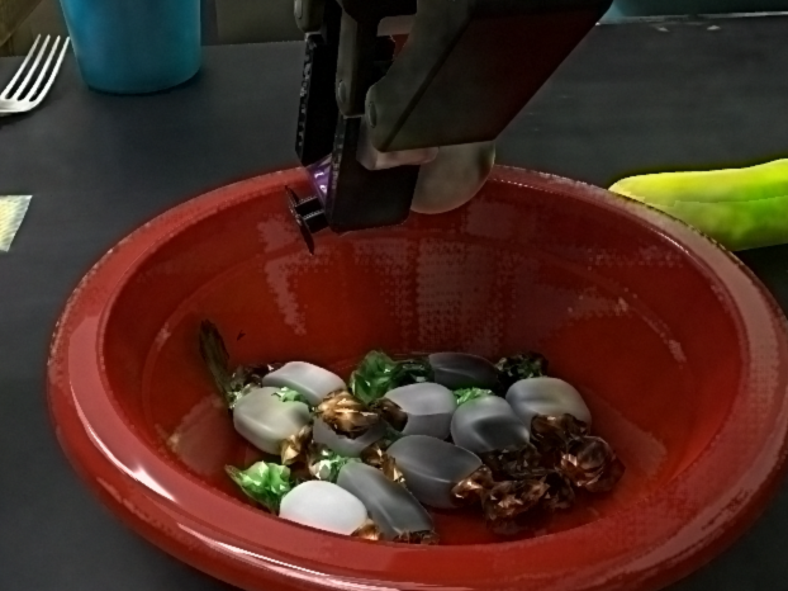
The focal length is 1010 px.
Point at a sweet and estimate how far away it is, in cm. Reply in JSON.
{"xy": [285, 434], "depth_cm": 27.5}
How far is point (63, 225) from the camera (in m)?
0.405
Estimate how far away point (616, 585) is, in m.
0.184
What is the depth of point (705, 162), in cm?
41.5
